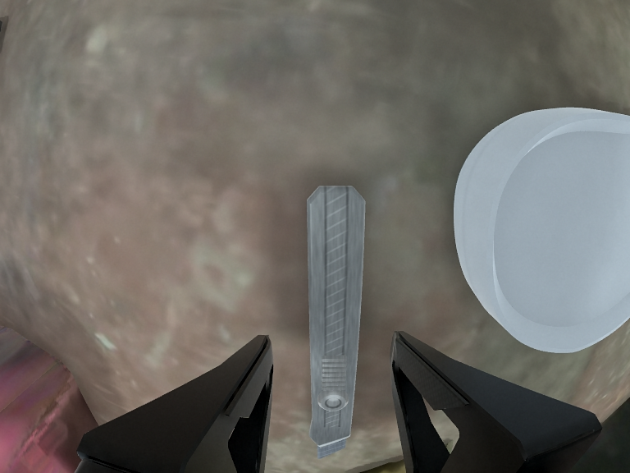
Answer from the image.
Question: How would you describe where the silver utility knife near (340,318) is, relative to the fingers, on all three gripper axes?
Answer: 0.003 m to the right, then 0.006 m up, then 0.015 m forward

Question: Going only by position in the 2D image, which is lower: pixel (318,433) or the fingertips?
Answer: pixel (318,433)

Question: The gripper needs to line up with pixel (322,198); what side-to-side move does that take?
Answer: 0.004 m to the left

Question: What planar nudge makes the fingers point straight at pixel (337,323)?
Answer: 0.002 m to the right, then 0.003 m up

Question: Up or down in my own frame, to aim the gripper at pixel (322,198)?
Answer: up

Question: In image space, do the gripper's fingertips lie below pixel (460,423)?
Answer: no

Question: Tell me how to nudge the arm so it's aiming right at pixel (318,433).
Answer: 0.005 m to the left, then 0.072 m down

